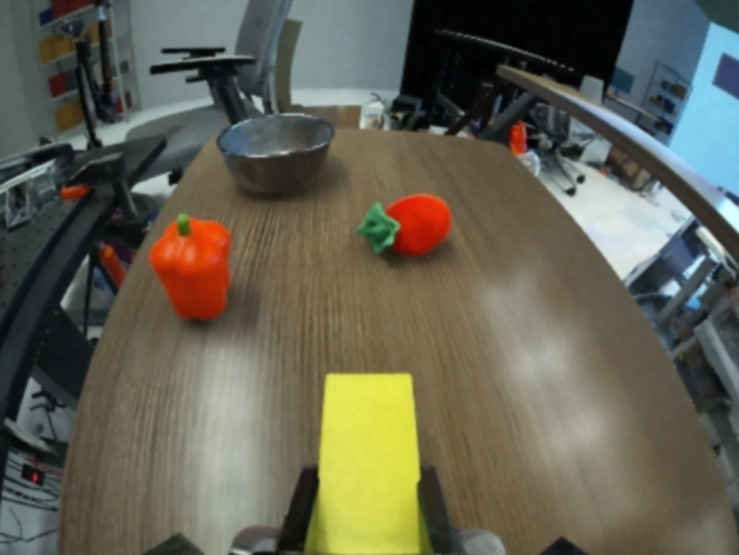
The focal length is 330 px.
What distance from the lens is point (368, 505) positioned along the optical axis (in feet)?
0.244

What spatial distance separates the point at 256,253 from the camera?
23.9 cm

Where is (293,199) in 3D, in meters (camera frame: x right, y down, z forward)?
(-0.071, -0.072, 0.294)

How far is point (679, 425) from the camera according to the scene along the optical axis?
0.151 meters

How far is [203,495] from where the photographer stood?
0.390 feet

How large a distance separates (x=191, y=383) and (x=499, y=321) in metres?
0.199

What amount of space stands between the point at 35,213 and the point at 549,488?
0.528 meters

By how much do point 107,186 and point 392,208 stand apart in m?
0.338

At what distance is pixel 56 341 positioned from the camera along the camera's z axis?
24.4cm

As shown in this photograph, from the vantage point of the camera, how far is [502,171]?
0.391m

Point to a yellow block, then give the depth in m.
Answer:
(361, 515), 0.072 m

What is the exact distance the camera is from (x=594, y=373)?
185 millimetres

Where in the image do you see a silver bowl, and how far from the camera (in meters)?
[280, 144], 0.352 meters

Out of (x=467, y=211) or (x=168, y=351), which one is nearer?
(x=168, y=351)

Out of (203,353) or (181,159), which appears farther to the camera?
(181,159)

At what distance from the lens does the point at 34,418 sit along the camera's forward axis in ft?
2.018

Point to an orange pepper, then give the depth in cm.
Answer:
[206,256], 15.7 cm

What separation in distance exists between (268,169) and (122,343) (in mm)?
182

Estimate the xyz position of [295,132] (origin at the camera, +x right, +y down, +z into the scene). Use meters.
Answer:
(-0.085, -0.166, 0.346)

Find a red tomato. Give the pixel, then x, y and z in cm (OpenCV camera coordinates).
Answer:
(410, 229), at (2.8, -3.3, 22.5)

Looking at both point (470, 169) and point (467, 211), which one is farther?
point (470, 169)
